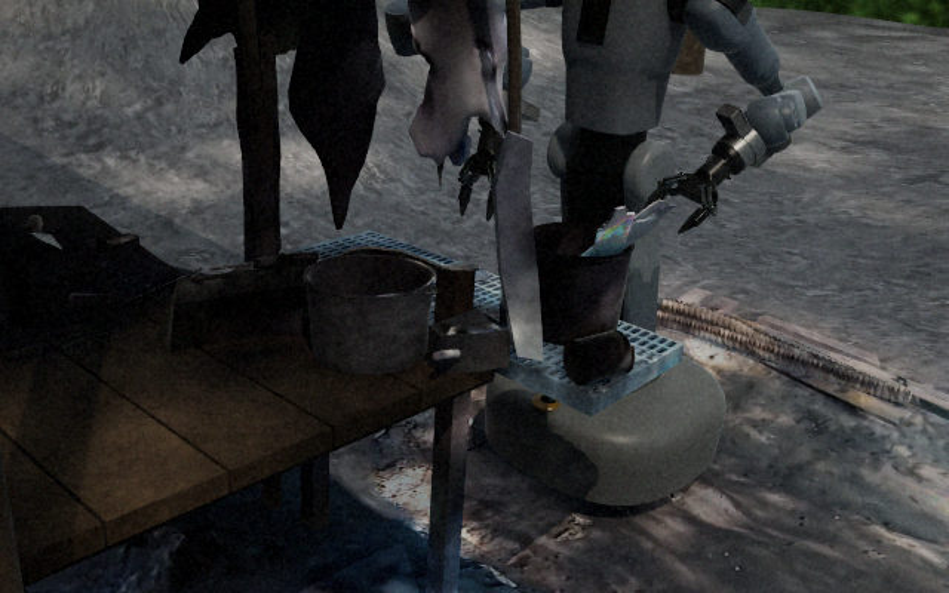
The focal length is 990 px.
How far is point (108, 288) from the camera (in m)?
2.40
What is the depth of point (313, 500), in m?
2.19
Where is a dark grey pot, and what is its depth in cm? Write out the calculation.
Pixel: (377, 323)
Edges: (308, 314), (429, 314)
Apparent size = 429 - 308 = 121 px
Real size ≈ 20.1 cm
Depth = focal length · real size / apparent size = 990 · 20.1 / 121 = 164.5 cm
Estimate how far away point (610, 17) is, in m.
2.00
